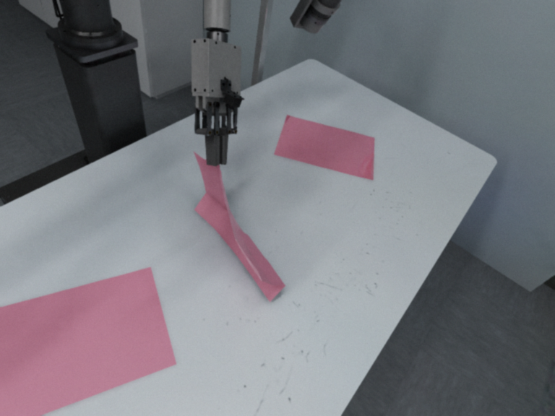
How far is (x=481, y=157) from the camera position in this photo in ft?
4.001

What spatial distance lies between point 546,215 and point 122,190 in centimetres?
176.5

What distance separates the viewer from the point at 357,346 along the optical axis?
720 millimetres

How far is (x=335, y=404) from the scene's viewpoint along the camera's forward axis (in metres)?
0.643

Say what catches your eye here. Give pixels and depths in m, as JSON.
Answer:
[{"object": "pink paper sheet", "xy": [329, 144], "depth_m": 1.126}]

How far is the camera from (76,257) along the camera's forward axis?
74.5 centimetres

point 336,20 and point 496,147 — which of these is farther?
point 336,20

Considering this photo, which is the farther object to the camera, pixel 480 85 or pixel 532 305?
pixel 532 305

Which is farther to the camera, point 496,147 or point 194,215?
point 496,147

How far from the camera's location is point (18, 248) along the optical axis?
0.738 m

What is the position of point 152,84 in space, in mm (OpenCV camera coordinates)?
(-797, -788, 2304)

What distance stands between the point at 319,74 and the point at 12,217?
110.3 cm

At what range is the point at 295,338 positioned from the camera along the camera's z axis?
27.94 inches

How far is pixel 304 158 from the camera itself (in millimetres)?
1062

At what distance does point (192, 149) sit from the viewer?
101.3 cm

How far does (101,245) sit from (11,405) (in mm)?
310

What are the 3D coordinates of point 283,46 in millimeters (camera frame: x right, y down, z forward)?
(35, -918, 2059)

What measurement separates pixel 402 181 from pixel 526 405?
119.1 centimetres
